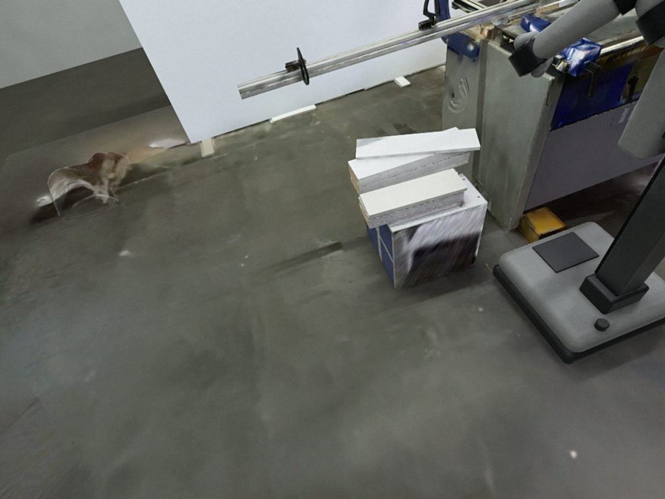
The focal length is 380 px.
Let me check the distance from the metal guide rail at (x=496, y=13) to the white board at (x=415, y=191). About 77 cm.
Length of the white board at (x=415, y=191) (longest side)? 40 cm end to end.
